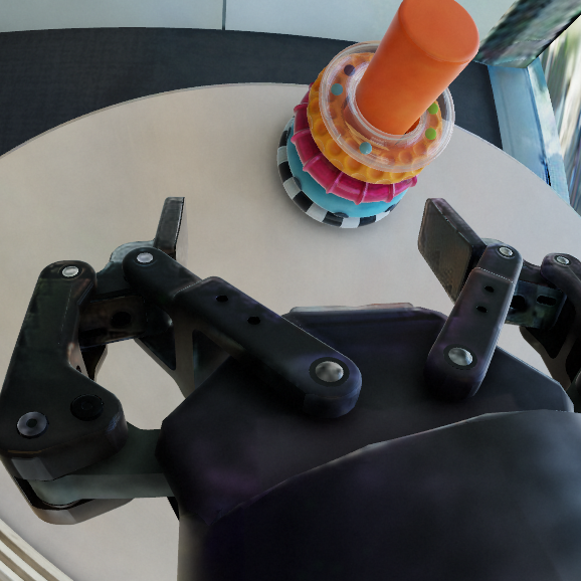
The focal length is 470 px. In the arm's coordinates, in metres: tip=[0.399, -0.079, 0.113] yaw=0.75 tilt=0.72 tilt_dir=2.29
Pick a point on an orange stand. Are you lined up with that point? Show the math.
Orange stand: pixel (444, 37)
Where the gripper would land, going straight down: (258, 266)
Error right in the image ≈ 0.064 m
Error up in the image ≈ 0.069 m
Image right, in the arm's axes = (cos(yaw), sin(yaw)) = (cos(0.75), sin(0.75)) = (0.732, 0.682)
Image up, in the arm's axes = (-sin(yaw), cos(yaw)) = (-0.682, 0.732)
Move = error right * image right + error up * image up = 0.064 * (0.732, 0.682) + 0.069 * (-0.682, 0.732) = (0.000, 0.094) m
Target = tip + move = (0.399, -0.079) + (0.000, 0.094) = (0.399, 0.015) m
Distance to move = sqrt(0.000^2 + 0.094^2) = 0.094 m
Lined up (within 0.02 m)? 0.094 >= 0.02, so no
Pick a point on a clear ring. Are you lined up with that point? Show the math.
Clear ring: pixel (348, 76)
Where the gripper would land, going straight down: (258, 266)
Error right in the image ≈ 0.041 m
Error up in the image ≈ 0.088 m
Image right, in the arm's axes = (cos(yaw), sin(yaw)) = (cos(0.75), sin(0.75)) = (0.732, 0.682)
Image up, in the arm's axes = (-sin(yaw), cos(yaw)) = (-0.682, 0.732)
Move = error right * image right + error up * image up = 0.041 * (0.732, 0.682) + 0.088 * (-0.682, 0.732) = (-0.030, 0.092) m
Target = tip + move = (0.399, -0.079) + (-0.030, 0.092) = (0.369, 0.013) m
Distance to move = sqrt((-0.030)^2 + 0.092^2) = 0.097 m
Lined up (within 0.02 m)? 0.097 >= 0.02, so no
